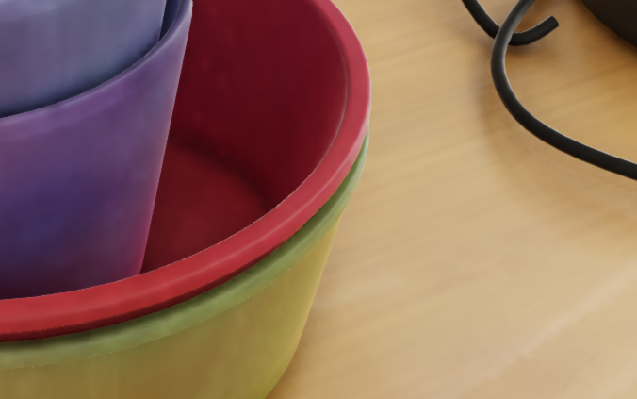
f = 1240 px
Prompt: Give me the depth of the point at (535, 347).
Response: About 240 mm

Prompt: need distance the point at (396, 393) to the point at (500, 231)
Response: About 52 mm

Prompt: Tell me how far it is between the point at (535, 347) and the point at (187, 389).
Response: About 77 mm

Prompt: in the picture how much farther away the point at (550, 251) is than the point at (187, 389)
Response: About 66 mm

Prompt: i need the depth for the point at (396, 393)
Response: About 230 mm

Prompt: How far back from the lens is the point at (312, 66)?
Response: About 233 mm

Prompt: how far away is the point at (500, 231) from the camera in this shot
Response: About 266 mm

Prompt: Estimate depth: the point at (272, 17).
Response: About 243 mm

